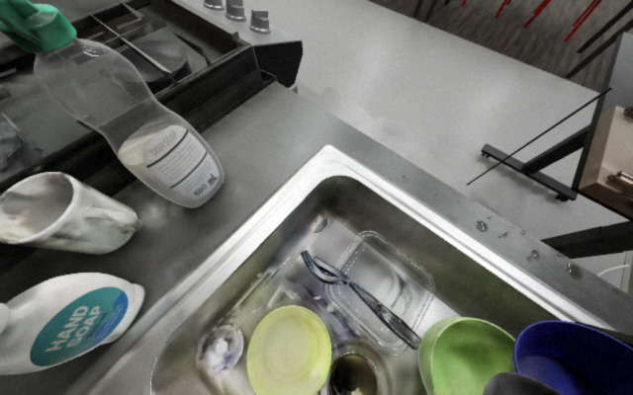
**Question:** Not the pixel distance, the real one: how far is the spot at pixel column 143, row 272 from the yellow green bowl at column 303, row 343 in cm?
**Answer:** 26.2 cm

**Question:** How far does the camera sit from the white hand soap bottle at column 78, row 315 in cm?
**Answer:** 17.8 cm

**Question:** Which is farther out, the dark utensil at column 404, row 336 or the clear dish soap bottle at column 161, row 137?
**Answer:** the dark utensil

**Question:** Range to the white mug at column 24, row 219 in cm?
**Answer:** 22.5 cm

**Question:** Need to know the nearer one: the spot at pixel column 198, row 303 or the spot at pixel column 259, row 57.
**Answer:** the spot at pixel column 198, row 303

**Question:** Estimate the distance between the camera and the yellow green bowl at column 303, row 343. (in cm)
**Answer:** 33.7 cm

